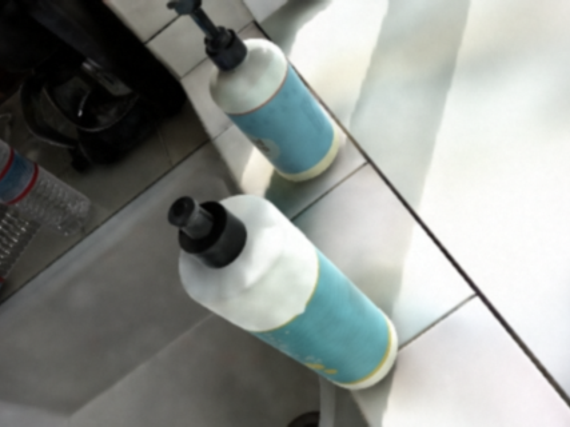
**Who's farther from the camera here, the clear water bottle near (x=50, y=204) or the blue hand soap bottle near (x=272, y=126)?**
clear water bottle

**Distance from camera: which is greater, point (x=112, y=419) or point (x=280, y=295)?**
point (x=112, y=419)

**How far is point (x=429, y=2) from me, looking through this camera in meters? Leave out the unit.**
0.544

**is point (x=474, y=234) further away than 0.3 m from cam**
yes

